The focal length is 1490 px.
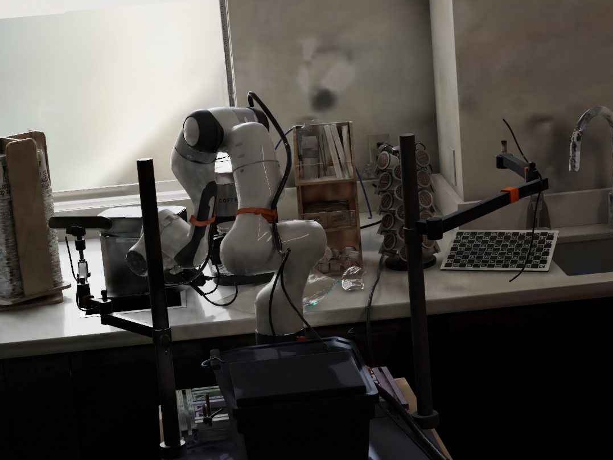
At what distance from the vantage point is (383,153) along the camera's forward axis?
4085 mm

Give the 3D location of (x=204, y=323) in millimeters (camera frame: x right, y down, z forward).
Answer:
(-264, 241, 3831)

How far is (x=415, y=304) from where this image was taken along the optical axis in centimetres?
324.0

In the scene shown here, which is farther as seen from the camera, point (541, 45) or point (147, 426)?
point (541, 45)

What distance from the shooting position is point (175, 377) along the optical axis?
12.695 ft

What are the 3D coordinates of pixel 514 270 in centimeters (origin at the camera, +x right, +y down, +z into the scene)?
(56.5, 11.1, 404.9)

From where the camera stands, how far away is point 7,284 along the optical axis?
4056 mm

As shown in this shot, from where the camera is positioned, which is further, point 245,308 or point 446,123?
point 446,123

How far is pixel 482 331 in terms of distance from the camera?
3.910m

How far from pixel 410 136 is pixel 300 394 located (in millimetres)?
610

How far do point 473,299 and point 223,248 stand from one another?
81.0 cm

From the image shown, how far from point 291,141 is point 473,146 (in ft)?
2.205

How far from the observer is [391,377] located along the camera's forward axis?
3.538 m

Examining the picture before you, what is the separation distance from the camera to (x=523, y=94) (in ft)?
14.392

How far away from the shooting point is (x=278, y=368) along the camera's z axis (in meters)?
3.112

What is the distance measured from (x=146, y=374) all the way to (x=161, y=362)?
2.205 ft

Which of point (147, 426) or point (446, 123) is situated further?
point (446, 123)
